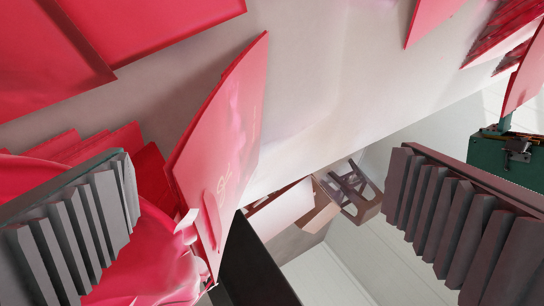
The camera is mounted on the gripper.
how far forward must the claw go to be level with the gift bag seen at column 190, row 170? 1.5 inches
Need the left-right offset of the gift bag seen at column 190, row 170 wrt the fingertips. Left 1.3 inches
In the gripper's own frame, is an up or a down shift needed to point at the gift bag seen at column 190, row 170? Down
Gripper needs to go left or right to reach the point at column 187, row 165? Left
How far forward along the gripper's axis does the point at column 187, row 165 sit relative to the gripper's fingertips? 1.4 inches
